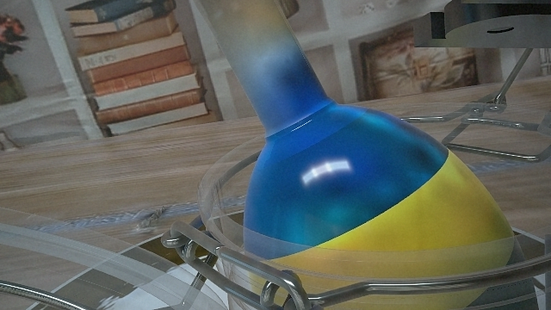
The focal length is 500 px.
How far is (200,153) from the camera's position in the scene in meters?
0.504

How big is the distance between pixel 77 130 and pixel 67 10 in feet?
0.479

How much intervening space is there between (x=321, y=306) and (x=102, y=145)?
577 mm

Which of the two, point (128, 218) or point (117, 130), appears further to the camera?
point (117, 130)

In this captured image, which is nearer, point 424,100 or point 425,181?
point 425,181

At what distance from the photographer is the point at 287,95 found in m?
0.102

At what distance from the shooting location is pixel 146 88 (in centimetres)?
61.3

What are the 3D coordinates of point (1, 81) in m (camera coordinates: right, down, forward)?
(-0.332, -0.089, 0.609)

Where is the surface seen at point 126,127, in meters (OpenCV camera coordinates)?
(-0.189, -0.034, 0.635)

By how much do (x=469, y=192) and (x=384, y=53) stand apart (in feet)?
1.744

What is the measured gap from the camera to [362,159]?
92mm

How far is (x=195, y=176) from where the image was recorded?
1.437 ft

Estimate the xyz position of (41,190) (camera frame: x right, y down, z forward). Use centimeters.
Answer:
(-21.7, 3.3, 46.6)

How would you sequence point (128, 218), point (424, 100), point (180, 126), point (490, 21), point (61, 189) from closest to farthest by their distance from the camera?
point (490, 21)
point (128, 218)
point (61, 189)
point (424, 100)
point (180, 126)

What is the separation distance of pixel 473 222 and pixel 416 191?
0.012m

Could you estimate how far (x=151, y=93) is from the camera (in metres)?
0.615

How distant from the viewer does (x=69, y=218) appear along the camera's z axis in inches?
15.34

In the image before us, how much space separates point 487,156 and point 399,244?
0.053 meters

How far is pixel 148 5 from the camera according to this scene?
1.912 ft

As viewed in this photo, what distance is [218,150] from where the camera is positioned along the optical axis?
0.506 m

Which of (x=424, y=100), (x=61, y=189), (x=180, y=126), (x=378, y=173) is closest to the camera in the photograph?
(x=378, y=173)

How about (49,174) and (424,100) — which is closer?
(49,174)

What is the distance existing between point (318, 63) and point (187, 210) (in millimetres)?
302
